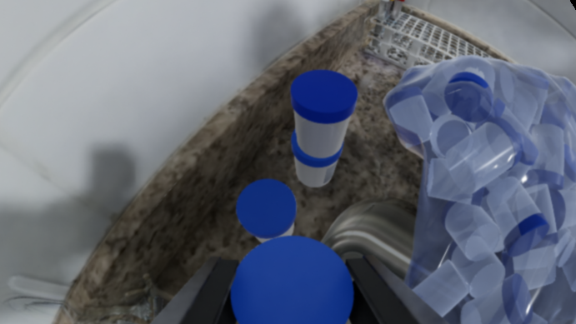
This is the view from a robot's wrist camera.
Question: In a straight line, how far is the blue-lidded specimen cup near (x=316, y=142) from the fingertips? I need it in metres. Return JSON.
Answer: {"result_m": 0.106}

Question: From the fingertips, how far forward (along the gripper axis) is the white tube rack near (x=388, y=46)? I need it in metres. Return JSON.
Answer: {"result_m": 0.244}

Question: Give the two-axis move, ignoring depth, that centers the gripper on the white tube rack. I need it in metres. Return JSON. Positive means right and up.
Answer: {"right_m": 0.168, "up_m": 0.242}

